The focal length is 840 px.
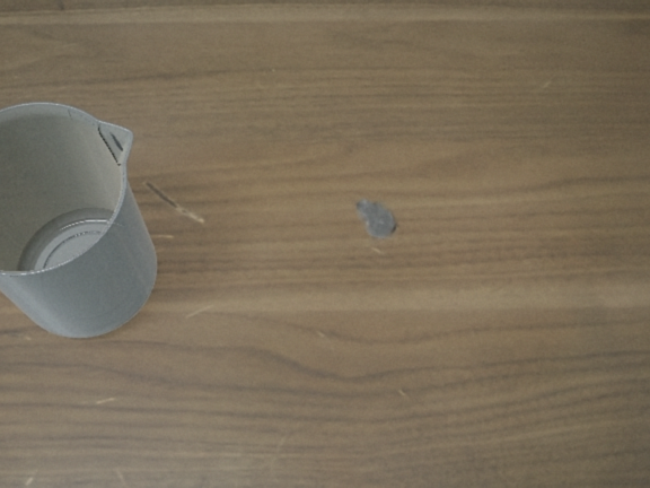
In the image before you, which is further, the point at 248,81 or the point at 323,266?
the point at 248,81

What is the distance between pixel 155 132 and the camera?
45.2 centimetres

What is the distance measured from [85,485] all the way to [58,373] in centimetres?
5.4

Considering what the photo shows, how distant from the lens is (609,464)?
38.0cm

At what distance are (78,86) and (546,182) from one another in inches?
10.15

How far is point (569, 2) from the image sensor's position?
48.8 cm

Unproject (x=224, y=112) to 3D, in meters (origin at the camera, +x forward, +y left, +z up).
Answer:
(0.457, 0.055, 0.071)

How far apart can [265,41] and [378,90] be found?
0.071 meters

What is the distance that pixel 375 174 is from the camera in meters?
0.442

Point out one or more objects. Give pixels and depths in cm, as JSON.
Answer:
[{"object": "measuring cup", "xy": [36, 201], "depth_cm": 40.2}]

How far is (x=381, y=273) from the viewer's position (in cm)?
41.9

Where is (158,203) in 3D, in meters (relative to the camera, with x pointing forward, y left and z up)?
(0.435, 0.086, 0.021)

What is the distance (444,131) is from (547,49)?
0.269 ft

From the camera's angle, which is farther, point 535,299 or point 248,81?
point 248,81

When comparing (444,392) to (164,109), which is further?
(164,109)

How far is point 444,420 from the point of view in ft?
1.275

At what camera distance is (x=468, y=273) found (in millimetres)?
418

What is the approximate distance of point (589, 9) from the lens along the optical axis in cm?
48.6
